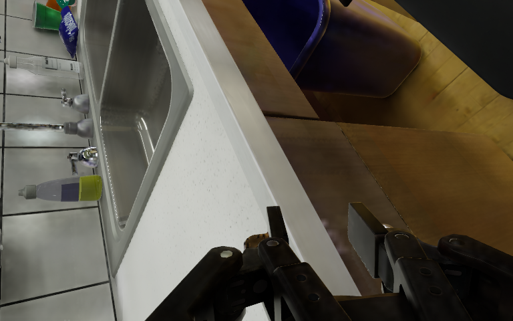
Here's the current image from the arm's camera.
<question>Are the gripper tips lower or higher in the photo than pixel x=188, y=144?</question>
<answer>lower</answer>
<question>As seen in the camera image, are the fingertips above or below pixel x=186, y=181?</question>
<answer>below</answer>
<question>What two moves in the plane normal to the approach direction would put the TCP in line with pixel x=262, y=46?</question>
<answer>1.3 centimetres to the left, 12.4 centimetres up</answer>
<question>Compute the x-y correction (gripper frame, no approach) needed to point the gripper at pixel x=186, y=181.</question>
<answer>11.1 centimetres to the left, 4.4 centimetres down</answer>
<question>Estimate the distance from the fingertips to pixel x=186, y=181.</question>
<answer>23.9 centimetres</answer>
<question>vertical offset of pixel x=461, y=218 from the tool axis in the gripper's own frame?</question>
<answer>11.1 centimetres down</answer>
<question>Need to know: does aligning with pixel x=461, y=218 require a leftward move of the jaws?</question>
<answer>no</answer>
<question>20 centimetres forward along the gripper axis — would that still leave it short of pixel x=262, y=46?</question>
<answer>yes</answer>
